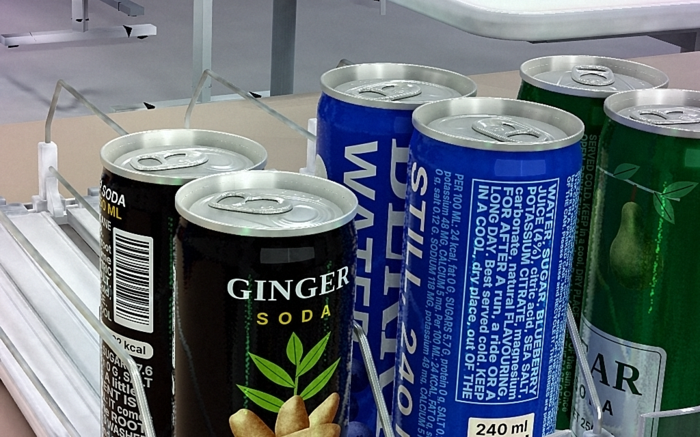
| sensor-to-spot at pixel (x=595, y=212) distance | 49.6 centimetres |
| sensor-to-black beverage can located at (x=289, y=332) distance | 41.6 centimetres |
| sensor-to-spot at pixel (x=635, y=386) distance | 49.4 centimetres |
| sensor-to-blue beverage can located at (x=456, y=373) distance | 45.7 centimetres |
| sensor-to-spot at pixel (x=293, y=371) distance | 42.1 centimetres |
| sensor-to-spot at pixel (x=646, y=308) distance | 48.4 centimetres |
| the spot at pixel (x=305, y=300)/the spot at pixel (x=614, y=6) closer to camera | The spot at pixel (x=305, y=300) |
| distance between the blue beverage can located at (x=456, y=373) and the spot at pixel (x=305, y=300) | 6.5 centimetres |
